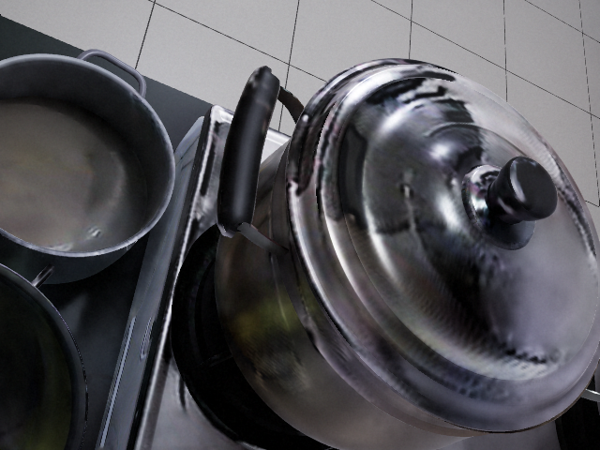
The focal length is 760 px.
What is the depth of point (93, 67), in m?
0.77
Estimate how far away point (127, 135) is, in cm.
82.6
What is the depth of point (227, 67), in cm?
201.8
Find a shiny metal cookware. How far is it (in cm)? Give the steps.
Location: (405, 270)
Edges: (334, 75), (559, 412)
Size in pixels = sqrt((559 - 334)**2 + (412 - 75)**2) = 405 px
Actual size ~ 27.2 cm
Depth = focal length * actual size / size in pixels = 760 * 27.2 / 405 = 51.0 cm
